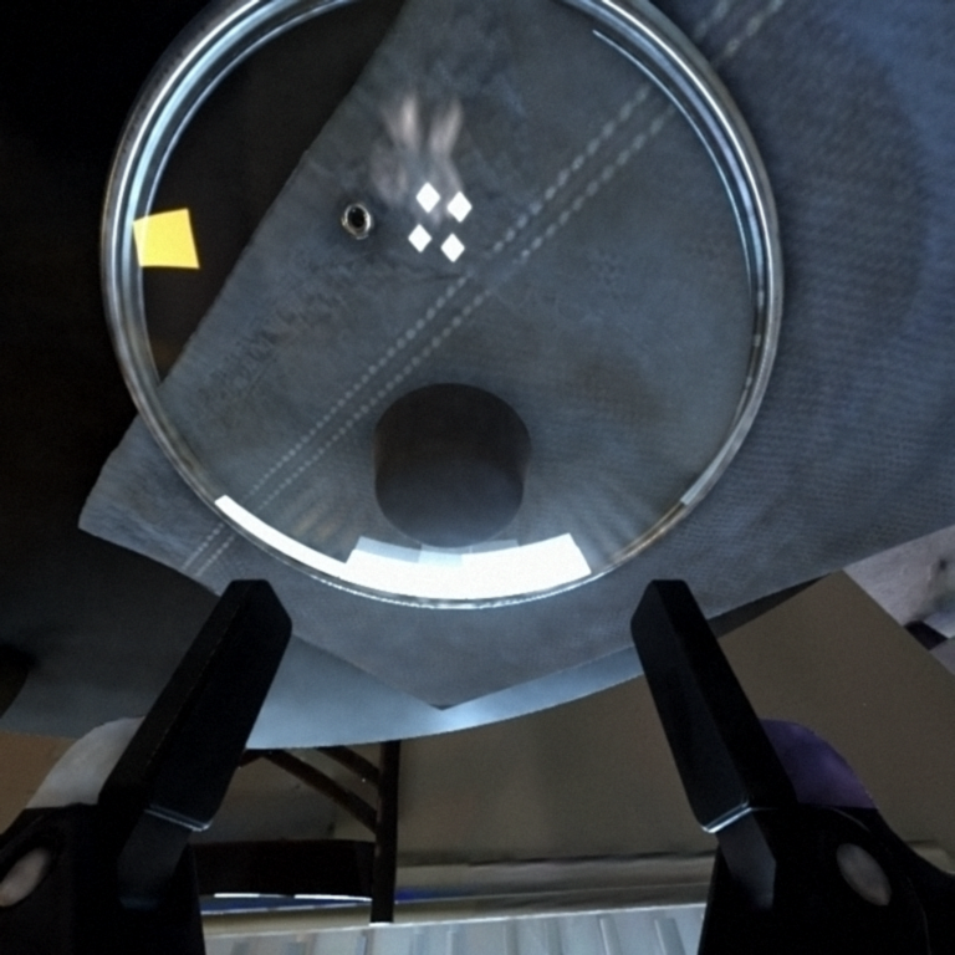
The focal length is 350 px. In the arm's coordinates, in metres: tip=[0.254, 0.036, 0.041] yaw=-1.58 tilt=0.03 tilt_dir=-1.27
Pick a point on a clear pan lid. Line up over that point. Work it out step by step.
Clear pan lid: pixel (433, 245)
Where the gripper would land: (462, 491)
Gap right in the picture ≈ -0.008 m
Gap up in the picture ≈ 0.066 m
Picture right, in the arm's axes = (cos(yaw), sin(yaw)) = (cos(-1.58), sin(-1.58)) = (-0.009, -1.000)
Picture up, in the arm's axes = (-sin(yaw), cos(yaw)) = (1.000, -0.009)
Move = gap right * picture right + gap up * picture up = -0.008 * (-0.009, -1.000) + 0.066 * (1.000, -0.009) = (0.066, 0.007) m
Target = tip + move = (0.254, 0.036) + (0.066, 0.007) = (0.320, 0.043) m
Length of the move = sqrt(0.066^2 + 0.007^2) = 0.066 m
Lined up before the move (within 0.02 m)? 0.066 >= 0.02, so no
